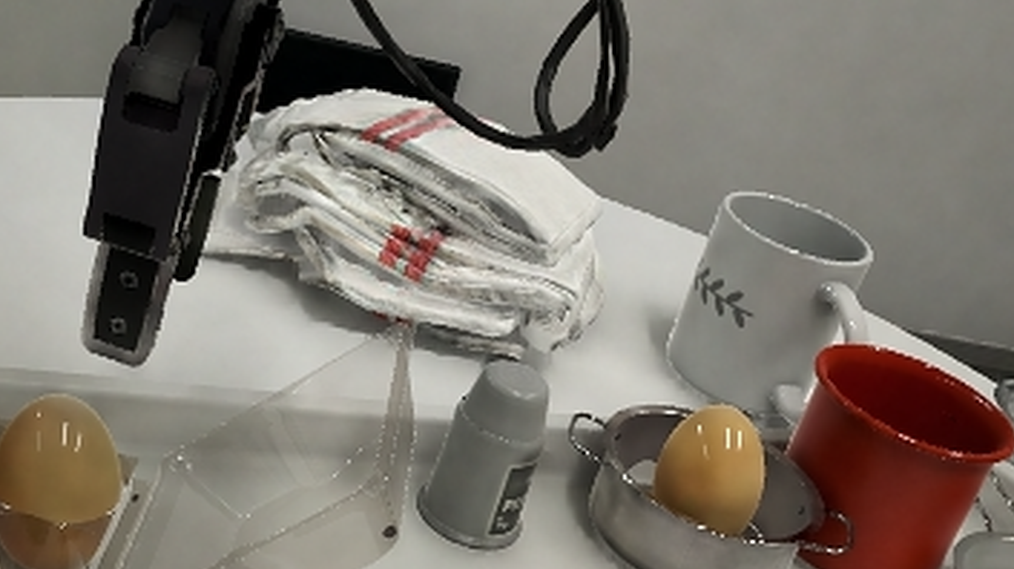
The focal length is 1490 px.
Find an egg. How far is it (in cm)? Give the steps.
Position in the image: (50, 466)
Edges: (54, 393), (54, 523)
Apparent size = 523 − 393 = 130 px
Real size ≈ 4.3 cm
Distance from the camera = focal length × real size ÷ apparent size = 1490 × 4.3 ÷ 130 = 49.3 cm
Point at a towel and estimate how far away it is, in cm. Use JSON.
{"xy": [501, 208], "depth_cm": 78.0}
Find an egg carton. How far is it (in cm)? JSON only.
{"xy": [254, 504], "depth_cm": 52.3}
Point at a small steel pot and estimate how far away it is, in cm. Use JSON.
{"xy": [630, 521], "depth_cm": 62.0}
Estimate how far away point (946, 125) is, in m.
1.31
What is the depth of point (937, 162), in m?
1.32
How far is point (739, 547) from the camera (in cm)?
60.3
